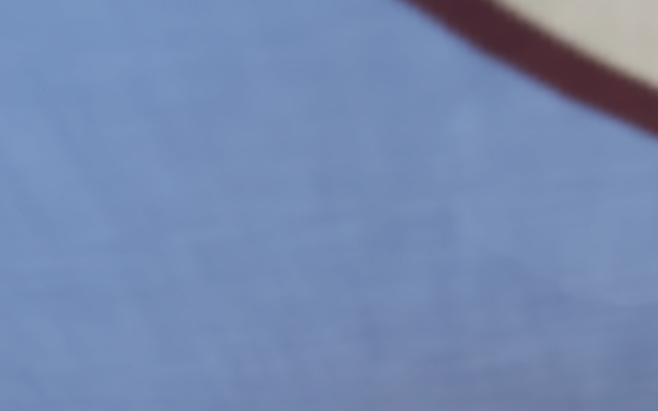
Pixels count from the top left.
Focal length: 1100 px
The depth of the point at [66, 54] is 3.1 in.
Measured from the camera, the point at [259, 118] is 3.3 in away.
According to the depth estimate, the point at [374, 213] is 3.5 in from the camera.
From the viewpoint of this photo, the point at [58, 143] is 3.4 in away.
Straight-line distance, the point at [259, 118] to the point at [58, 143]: 0.6 in.
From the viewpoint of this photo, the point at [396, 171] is 3.4 in away.
